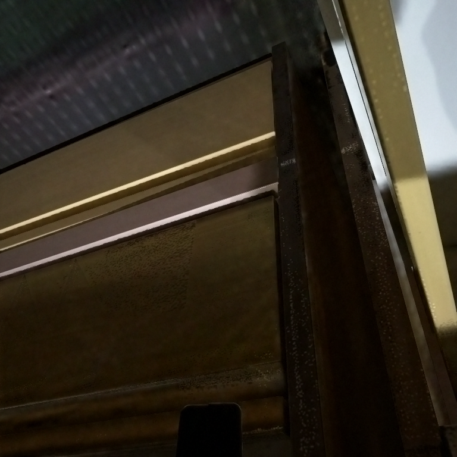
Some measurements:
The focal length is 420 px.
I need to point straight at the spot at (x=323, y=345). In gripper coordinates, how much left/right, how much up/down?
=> 7.0 cm to the right, 13.2 cm down
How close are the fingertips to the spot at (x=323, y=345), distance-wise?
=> approx 21.6 cm
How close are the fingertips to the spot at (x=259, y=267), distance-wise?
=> approx 24.3 cm
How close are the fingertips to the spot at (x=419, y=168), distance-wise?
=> approx 11.1 cm
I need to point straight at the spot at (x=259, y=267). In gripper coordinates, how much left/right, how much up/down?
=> 2.8 cm to the right, 10.7 cm down
